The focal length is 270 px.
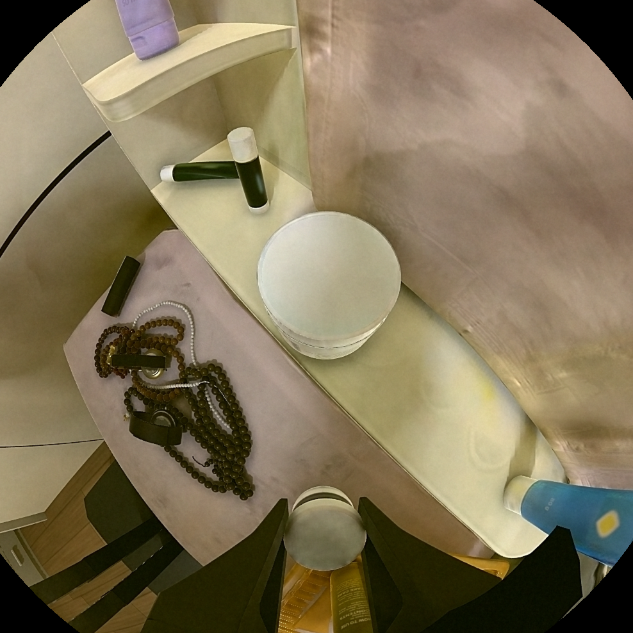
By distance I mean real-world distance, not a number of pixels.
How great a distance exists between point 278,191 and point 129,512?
1.039 metres

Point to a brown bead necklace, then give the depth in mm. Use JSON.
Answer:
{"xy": [152, 343], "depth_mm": 248}

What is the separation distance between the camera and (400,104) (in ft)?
0.234

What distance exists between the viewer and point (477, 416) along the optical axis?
0.479 ft

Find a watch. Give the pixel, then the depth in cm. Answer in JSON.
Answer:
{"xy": [156, 362], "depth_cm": 22.8}

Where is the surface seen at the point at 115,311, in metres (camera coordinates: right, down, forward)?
(-0.237, -0.007, 0.255)

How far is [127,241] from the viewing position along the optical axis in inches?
16.91

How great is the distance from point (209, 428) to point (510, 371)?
0.815 feet

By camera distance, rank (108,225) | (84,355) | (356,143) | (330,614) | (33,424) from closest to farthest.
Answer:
(356,143) → (330,614) → (84,355) → (108,225) → (33,424)

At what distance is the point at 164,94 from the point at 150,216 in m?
0.464

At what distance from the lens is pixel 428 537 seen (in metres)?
0.197

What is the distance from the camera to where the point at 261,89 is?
13.5 cm

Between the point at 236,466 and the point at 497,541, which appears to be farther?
the point at 236,466

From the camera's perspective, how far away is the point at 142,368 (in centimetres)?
23.8

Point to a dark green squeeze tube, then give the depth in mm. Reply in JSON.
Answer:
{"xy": [189, 173], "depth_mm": 189}

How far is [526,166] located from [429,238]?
0.065 metres

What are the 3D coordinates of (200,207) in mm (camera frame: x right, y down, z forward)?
(-94, -90, 193)

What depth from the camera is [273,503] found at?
21.1cm

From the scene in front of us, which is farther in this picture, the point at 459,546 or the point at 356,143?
the point at 459,546

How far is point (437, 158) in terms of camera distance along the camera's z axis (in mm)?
79

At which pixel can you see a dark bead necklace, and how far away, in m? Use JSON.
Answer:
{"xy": [230, 453], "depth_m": 0.217}
